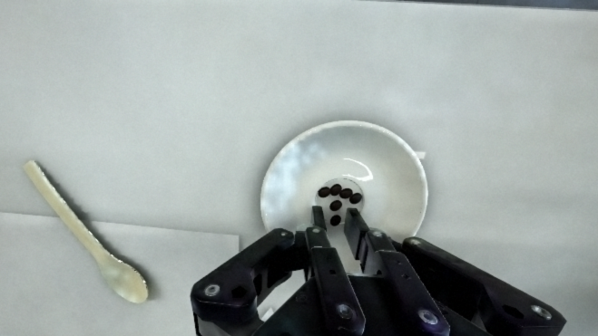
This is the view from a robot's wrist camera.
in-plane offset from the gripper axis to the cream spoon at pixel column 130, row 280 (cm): left: 18.8, down: 7.3
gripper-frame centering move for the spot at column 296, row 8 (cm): left: 3.0, up: 13.8
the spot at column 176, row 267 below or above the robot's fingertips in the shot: below
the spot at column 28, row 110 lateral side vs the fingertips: left
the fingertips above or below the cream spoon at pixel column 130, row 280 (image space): above
